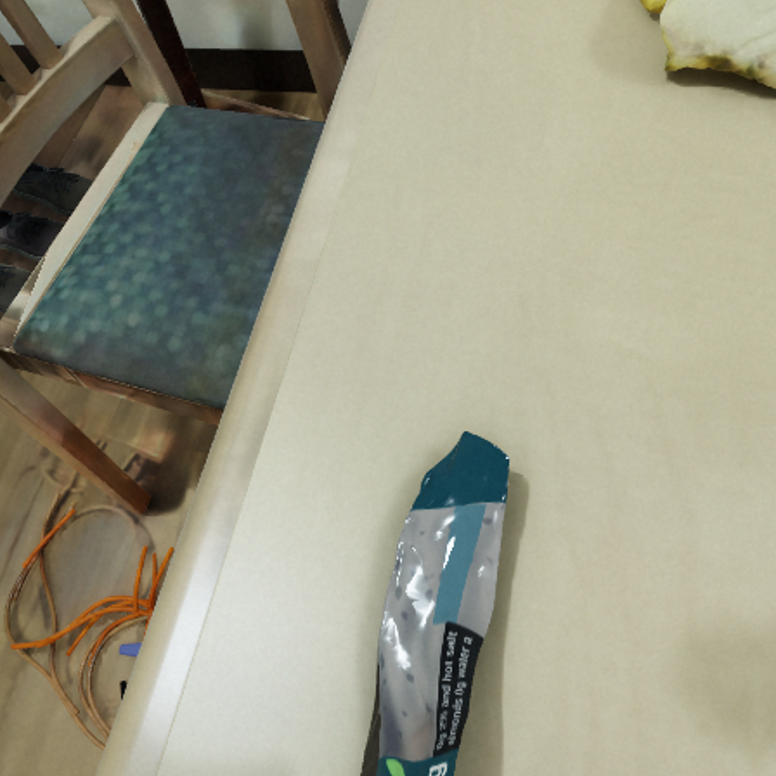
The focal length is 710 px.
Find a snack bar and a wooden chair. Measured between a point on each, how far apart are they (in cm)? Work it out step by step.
Snack bar: at (423, 756), depth ≈ 19.9 cm
Wooden chair: at (163, 217), depth ≈ 76.2 cm
Offset across the image ≈ 33.8 cm
Depth offset = 76.2 - 19.9 = 56.3 cm
Distance = sqrt(offset across the image^2 + depth offset^2) = sqrt(33.8^2 + 56.3^2) = 65.7 cm
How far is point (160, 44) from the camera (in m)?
1.185
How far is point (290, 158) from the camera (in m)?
0.778
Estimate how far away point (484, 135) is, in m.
0.352
